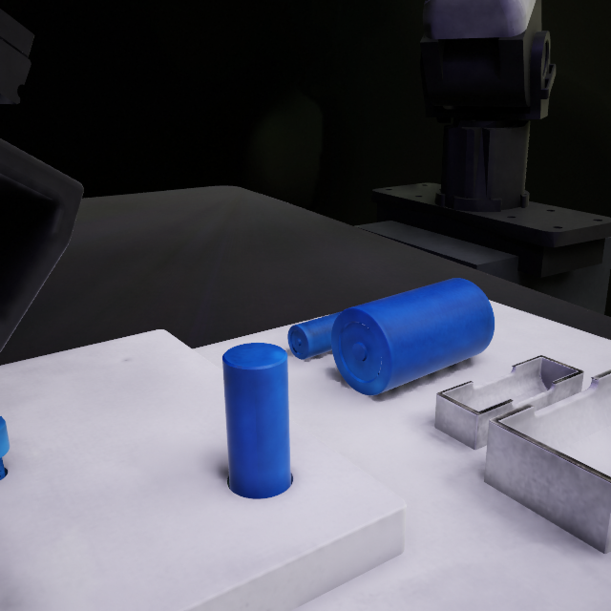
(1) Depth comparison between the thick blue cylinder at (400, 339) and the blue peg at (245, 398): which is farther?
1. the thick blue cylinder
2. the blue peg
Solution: 1
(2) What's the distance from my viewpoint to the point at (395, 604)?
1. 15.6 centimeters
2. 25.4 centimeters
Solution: 1
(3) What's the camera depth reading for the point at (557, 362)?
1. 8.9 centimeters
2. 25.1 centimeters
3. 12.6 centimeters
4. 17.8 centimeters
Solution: 2
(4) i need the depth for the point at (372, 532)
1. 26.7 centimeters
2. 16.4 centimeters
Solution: 2
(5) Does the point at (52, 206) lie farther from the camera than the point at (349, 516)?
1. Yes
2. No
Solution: 2
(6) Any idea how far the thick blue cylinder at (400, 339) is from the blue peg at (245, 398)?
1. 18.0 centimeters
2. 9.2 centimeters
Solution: 2
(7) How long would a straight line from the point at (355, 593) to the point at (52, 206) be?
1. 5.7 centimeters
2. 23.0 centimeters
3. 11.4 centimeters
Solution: 3
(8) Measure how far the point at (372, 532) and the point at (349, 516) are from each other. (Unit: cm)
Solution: 0.6 centimeters
